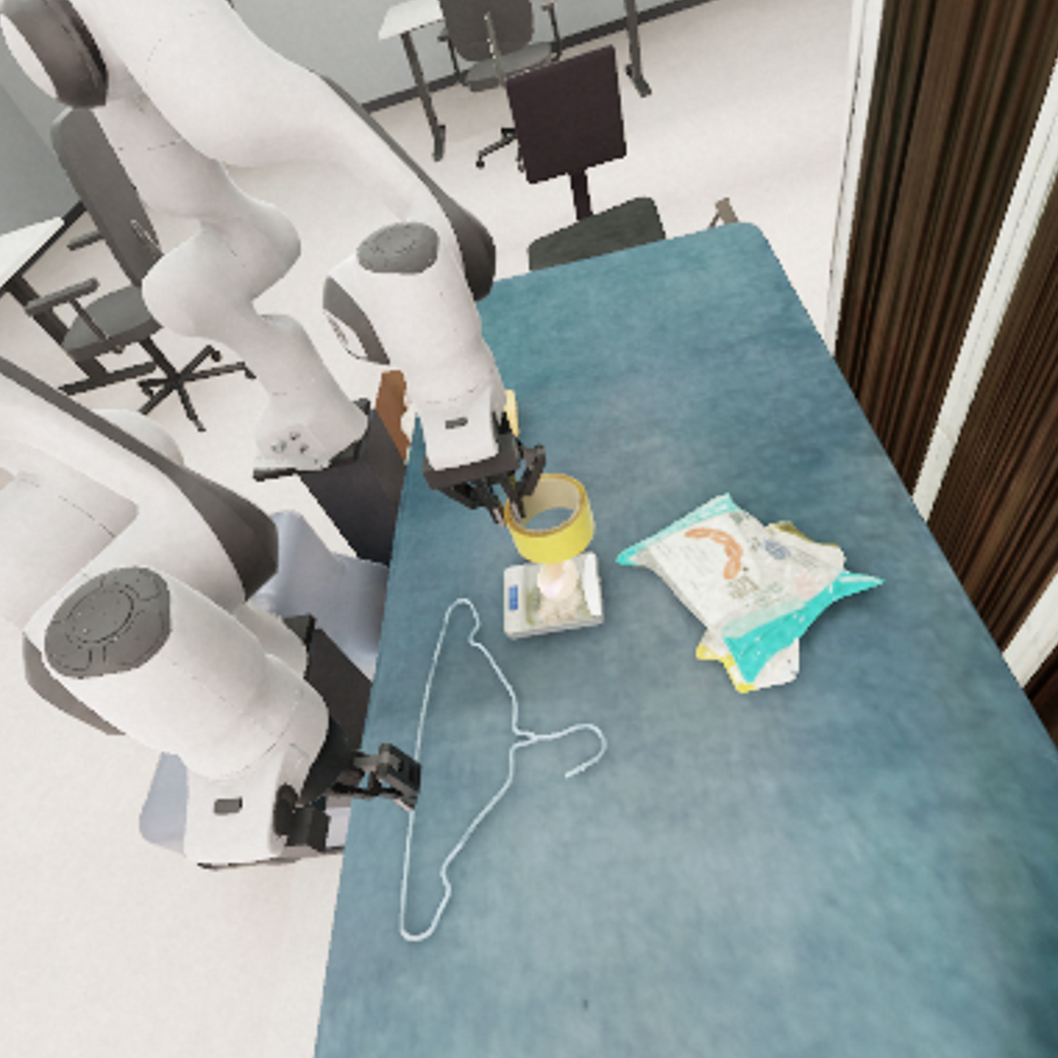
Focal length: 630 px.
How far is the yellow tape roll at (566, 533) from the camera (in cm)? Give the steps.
True size ~ 9.7 cm
Edge pixels: (512, 538), (586, 501)
Apparent size = sqrt((586 - 512)**2 + (538 - 501)**2) = 83 px
Distance = focal length * true size / apparent size = 630 * 9.7 / 83 = 73.6 cm
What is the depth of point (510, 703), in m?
0.75
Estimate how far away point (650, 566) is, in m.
0.81
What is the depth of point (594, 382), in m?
1.10
